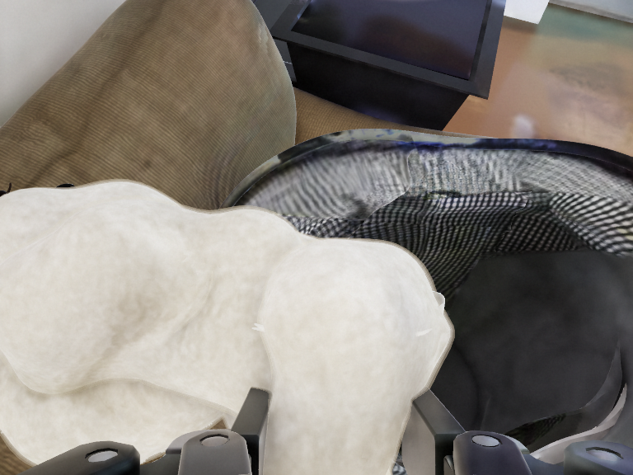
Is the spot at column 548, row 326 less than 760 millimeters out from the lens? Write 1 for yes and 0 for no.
1

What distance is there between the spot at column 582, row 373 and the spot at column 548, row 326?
83 millimeters

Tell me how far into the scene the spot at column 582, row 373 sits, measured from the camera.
464 millimeters

